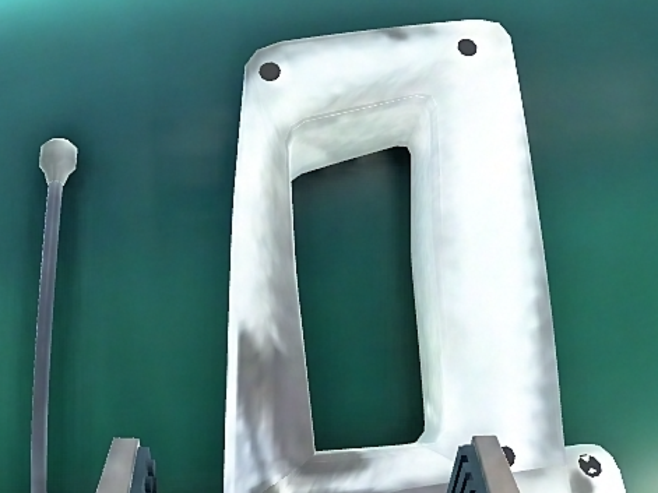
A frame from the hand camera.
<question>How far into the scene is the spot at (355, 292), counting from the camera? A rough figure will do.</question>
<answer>~9 in</answer>
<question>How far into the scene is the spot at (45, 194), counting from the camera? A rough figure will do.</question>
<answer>~9 in</answer>
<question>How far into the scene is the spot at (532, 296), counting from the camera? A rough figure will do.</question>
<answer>~7 in</answer>
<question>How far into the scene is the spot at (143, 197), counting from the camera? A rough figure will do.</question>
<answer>~9 in</answer>
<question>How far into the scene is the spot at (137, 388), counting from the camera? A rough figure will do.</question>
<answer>~8 in</answer>
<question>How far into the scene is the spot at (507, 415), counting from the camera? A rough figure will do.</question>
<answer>~7 in</answer>
